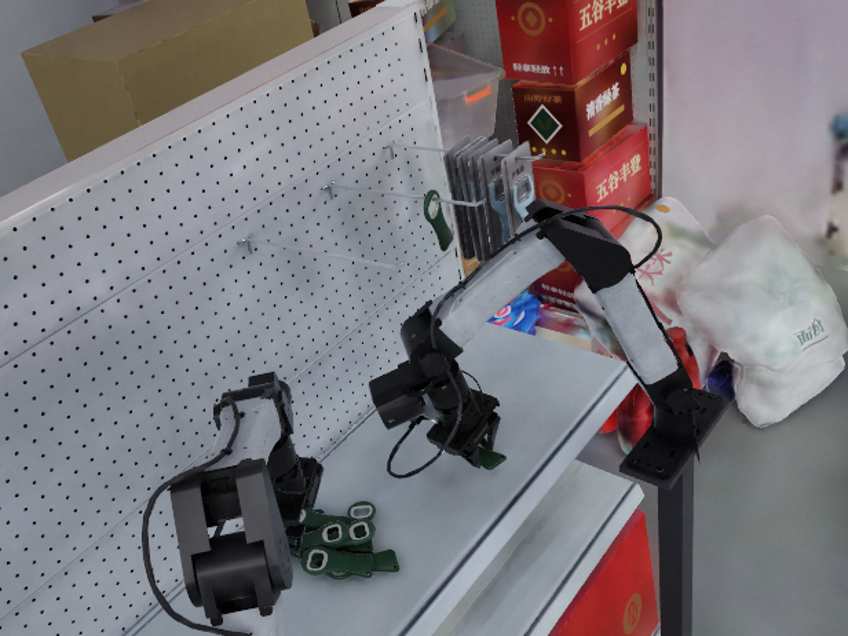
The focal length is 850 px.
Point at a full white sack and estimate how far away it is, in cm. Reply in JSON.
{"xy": [767, 293], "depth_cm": 250.5}
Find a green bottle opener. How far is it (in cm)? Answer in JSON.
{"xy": [318, 534], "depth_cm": 126.6}
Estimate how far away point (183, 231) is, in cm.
113.5
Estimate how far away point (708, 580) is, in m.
2.14
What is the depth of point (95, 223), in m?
1.04
